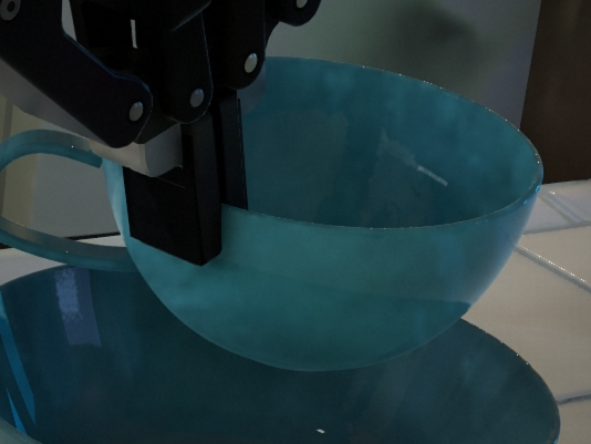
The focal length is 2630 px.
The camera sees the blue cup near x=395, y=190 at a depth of 0.642 m.
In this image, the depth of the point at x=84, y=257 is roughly 0.602 m.
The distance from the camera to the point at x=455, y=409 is 0.657 m.
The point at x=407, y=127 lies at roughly 0.642 m from the camera.
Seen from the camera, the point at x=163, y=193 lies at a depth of 0.554 m.
